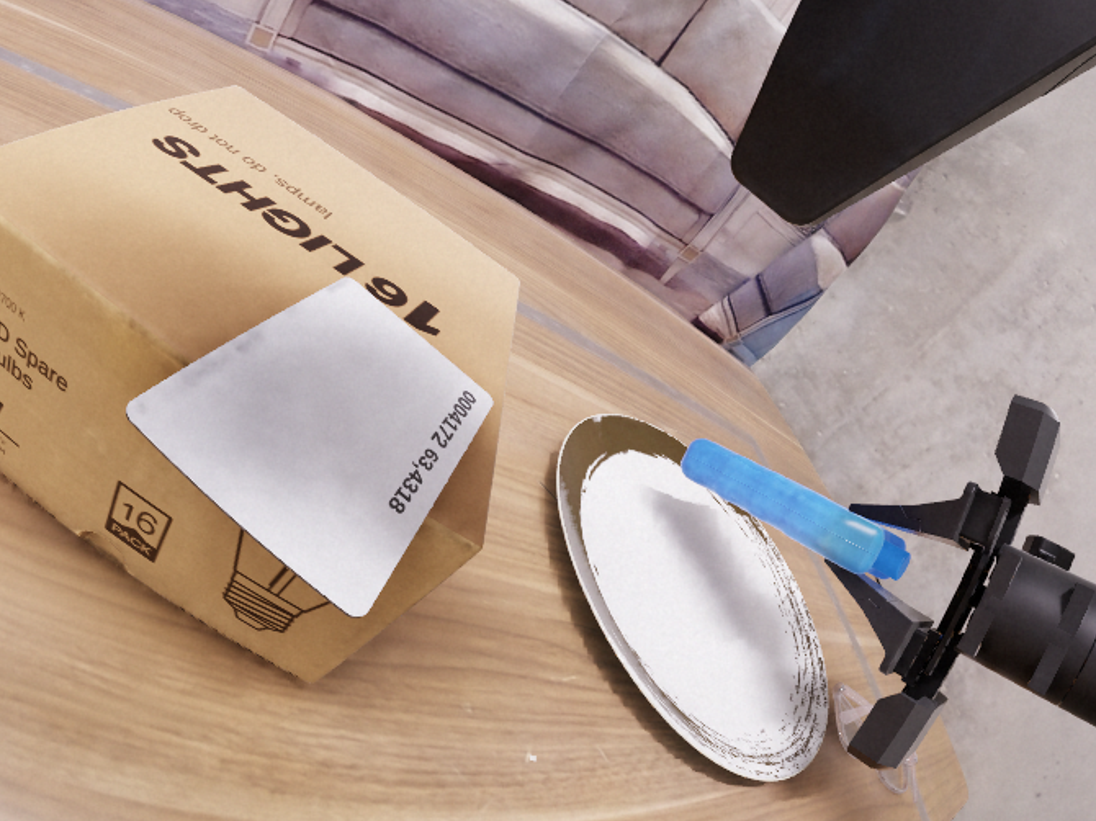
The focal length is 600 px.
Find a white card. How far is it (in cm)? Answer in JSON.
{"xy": [363, 394], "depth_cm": 13.1}
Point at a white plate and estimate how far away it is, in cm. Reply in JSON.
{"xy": [740, 599], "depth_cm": 35.6}
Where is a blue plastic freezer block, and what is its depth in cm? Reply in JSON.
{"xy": [710, 465], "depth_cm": 31.6}
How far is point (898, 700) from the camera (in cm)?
19.3
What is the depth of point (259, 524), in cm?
9.1
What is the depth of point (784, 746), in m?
0.259
